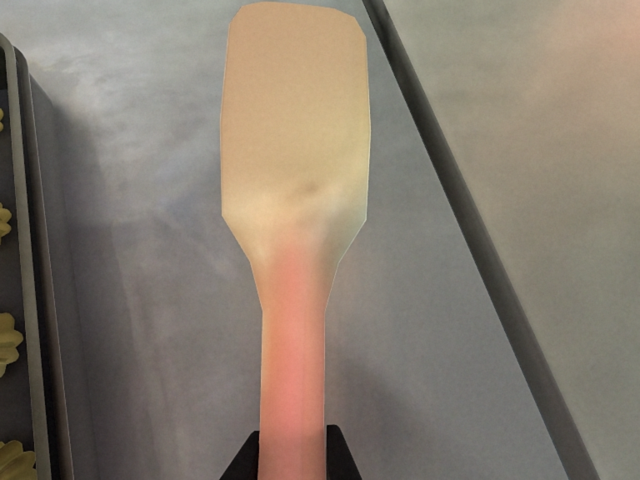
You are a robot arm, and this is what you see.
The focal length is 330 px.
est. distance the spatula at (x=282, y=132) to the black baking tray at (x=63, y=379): 14 centimeters.
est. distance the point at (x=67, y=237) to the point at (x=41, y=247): 3 centimeters.
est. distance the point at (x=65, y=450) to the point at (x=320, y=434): 11 centimeters.
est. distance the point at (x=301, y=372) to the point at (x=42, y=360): 12 centimeters.
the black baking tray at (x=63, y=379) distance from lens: 14 centimeters.
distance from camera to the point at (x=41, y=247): 15 centimeters.
